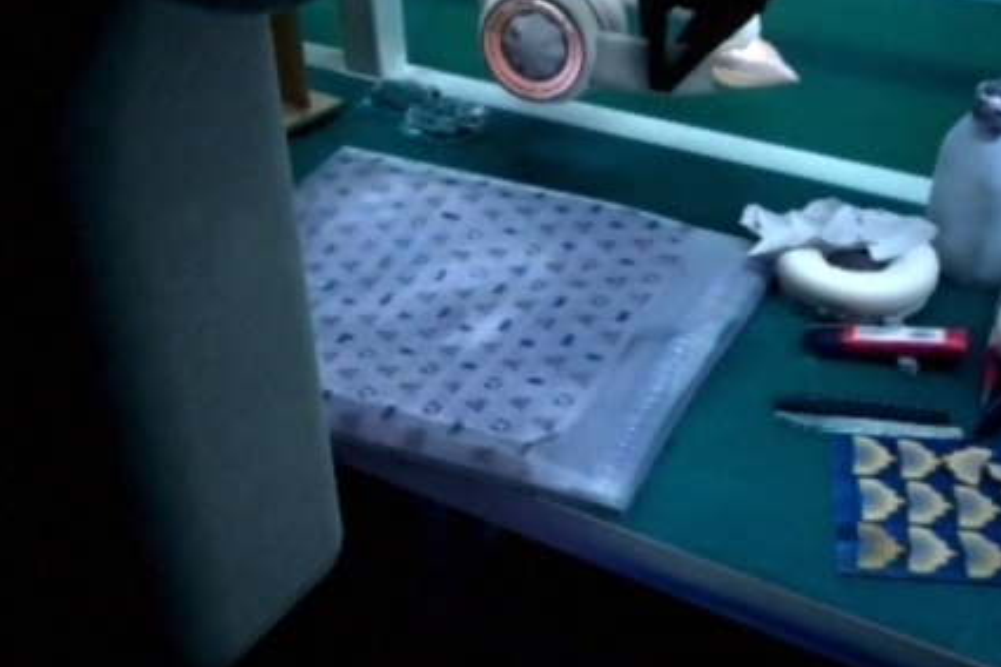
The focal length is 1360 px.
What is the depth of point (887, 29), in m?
1.18
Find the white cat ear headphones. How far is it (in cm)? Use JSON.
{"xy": [529, 8], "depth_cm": 84.3}
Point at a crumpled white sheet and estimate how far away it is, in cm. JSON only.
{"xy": [818, 233], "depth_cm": 80.8}
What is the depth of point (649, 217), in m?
0.86
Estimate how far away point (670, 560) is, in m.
0.64
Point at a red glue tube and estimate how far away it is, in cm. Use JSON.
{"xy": [908, 339], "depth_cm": 74.1}
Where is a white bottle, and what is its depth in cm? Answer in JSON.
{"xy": [983, 189], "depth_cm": 77.4}
